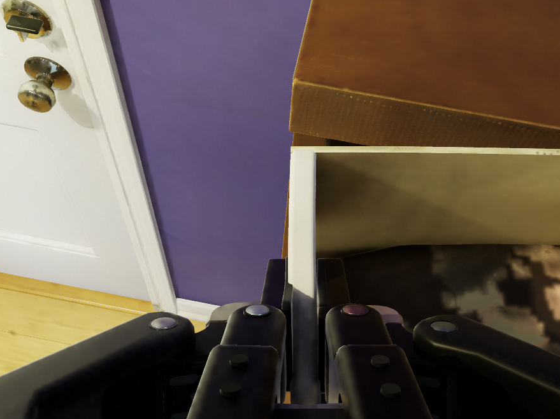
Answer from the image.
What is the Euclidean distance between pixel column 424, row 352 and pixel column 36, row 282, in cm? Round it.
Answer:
179 centimeters
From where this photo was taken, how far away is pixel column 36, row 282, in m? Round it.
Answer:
1.79 meters
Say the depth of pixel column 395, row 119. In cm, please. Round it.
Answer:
27 centimeters
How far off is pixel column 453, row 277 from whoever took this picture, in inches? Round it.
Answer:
9 inches
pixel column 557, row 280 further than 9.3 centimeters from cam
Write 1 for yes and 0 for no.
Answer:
1
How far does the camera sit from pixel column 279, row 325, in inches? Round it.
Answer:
5 inches
